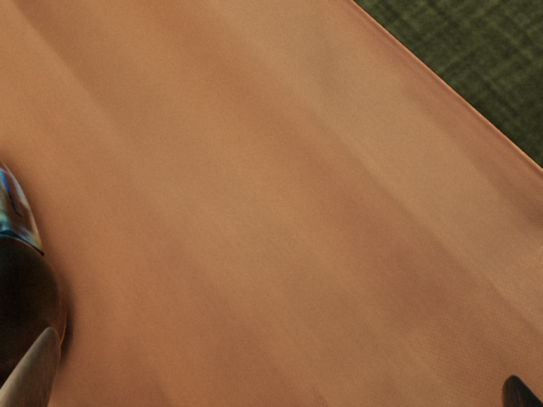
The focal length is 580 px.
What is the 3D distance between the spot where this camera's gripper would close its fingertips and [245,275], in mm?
140

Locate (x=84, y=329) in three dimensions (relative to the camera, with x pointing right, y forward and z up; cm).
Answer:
(-8.6, 26.6, -5.8)

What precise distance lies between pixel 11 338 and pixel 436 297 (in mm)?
172

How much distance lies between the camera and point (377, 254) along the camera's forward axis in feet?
0.841

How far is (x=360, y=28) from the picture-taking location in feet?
0.969

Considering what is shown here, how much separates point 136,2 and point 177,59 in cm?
4.7

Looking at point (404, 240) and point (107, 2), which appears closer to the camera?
point (404, 240)

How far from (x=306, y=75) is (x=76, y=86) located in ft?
0.405

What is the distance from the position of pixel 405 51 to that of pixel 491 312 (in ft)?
0.432

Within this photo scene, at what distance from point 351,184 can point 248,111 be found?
0.065 meters

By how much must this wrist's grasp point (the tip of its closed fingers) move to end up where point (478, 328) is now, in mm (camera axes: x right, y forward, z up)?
(84, 117, -17)

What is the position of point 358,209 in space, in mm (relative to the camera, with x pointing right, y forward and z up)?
(39, 264, -3)

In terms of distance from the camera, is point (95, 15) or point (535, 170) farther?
point (95, 15)

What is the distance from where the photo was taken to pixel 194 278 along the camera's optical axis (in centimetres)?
26.6

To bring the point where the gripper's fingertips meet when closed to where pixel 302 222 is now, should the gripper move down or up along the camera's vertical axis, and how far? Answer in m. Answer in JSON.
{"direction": "up", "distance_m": 0.026}

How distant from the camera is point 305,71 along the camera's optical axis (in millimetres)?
292

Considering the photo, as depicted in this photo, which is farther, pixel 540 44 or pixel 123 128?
pixel 540 44

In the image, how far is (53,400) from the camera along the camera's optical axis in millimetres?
257

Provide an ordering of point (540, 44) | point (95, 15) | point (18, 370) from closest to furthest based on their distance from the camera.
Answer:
1. point (18, 370)
2. point (95, 15)
3. point (540, 44)

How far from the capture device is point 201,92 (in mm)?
298

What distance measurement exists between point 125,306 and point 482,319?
157 millimetres

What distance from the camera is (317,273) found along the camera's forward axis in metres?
0.258

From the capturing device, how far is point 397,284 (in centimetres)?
25.1

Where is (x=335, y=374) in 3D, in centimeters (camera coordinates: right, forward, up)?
(2.7, 24.3, -7.1)

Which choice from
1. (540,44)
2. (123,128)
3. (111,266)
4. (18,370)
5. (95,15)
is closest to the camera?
(18,370)

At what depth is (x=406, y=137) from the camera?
10.72 inches

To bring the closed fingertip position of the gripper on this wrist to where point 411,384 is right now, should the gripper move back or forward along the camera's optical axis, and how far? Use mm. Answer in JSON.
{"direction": "forward", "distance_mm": 114}
